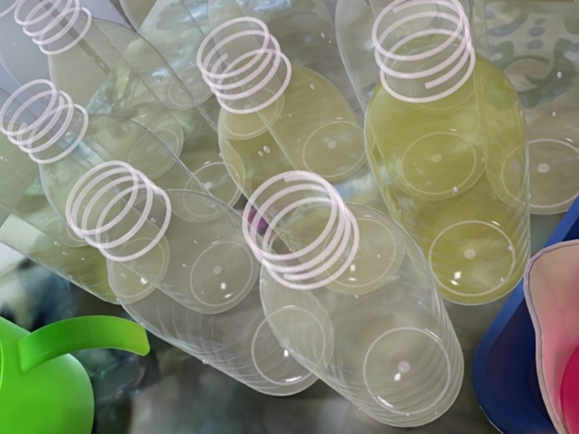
If I'm looking through this camera, how far away is the spot at pixel (40, 378)?
(A) 13.7 centimetres
(B) 20.9 centimetres
(C) 31.9 centimetres
C

Which lies at the greater depth: the standing clear bottle near (353, 304) or the spot at pixel (522, 279)?
(A) the standing clear bottle near (353, 304)
(B) the spot at pixel (522, 279)
B

Where along the depth axis is the spot at pixel (560, 309), counting from the camera?
(A) 13.7 centimetres
(B) 22.3 centimetres
B

Need to know the nearer one: the spot at pixel (544, 379) or the spot at pixel (570, 355).
(A) the spot at pixel (544, 379)
(B) the spot at pixel (570, 355)
A

